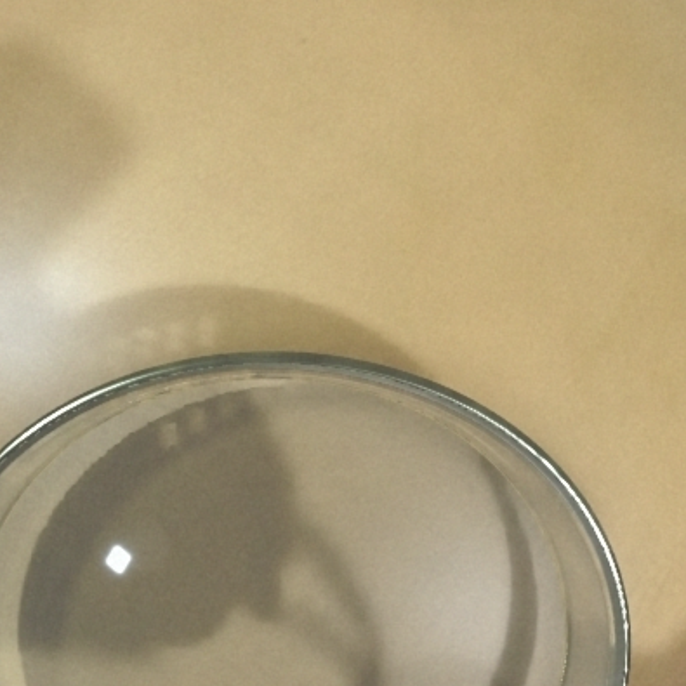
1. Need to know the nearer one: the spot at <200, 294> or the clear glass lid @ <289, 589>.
It looks like the clear glass lid @ <289, 589> is nearer.
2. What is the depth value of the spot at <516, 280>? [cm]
Approximately 17.0cm.
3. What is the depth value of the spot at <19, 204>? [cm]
About 15.2cm.
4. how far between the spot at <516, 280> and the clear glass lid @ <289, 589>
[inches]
About 4.8in, straight-line.
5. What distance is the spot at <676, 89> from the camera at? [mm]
189mm or so.
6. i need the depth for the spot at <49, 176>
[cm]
Maybe 15.4cm.
